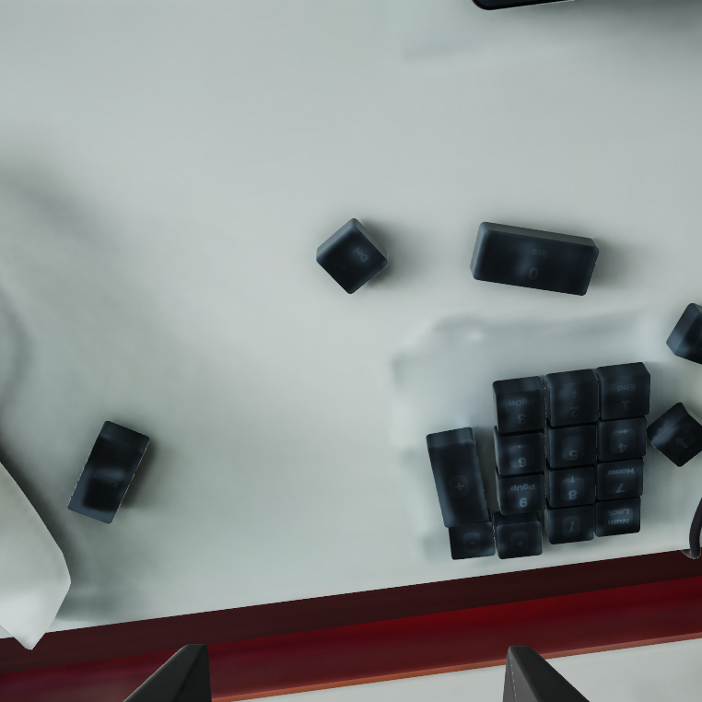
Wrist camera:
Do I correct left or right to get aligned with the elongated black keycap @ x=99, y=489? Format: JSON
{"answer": "left"}
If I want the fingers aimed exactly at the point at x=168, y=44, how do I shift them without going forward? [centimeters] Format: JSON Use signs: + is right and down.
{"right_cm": -5.1, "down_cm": -7.9}
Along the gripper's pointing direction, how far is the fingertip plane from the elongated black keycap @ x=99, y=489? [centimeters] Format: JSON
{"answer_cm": 15.7}
